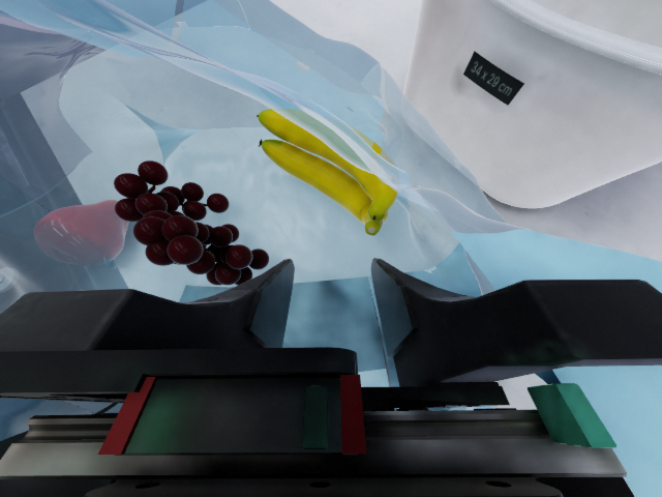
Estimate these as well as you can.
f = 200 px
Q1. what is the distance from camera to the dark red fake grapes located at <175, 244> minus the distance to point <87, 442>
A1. Seen from the camera, the dark red fake grapes located at <175, 244> lies further off than point <87, 442> by about 10 centimetres.

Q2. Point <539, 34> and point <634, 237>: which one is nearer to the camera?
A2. Measured from the camera, the closer of point <539, 34> and point <634, 237> is point <539, 34>.

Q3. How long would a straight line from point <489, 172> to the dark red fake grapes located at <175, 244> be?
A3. The vector from point <489, 172> to the dark red fake grapes located at <175, 244> has a length of 28 centimetres.

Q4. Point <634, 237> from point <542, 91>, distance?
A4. The real-world distance between point <634, 237> and point <542, 91> is approximately 21 centimetres.

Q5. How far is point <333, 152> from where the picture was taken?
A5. The range from the camera to point <333, 152> is 19 centimetres.

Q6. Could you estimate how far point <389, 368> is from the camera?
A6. The range from the camera to point <389, 368> is 16 centimetres.

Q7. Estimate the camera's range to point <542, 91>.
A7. Measured from the camera, point <542, 91> is 14 centimetres away.

